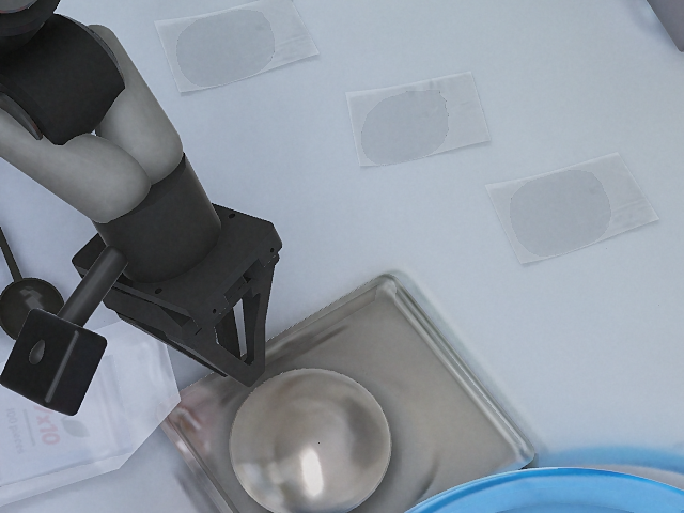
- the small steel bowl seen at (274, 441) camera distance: 865 mm
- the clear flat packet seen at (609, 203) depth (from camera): 959 mm
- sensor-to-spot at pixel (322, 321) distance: 901 mm
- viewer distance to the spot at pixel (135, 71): 756 mm
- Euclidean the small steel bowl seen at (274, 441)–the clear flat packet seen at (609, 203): 265 mm
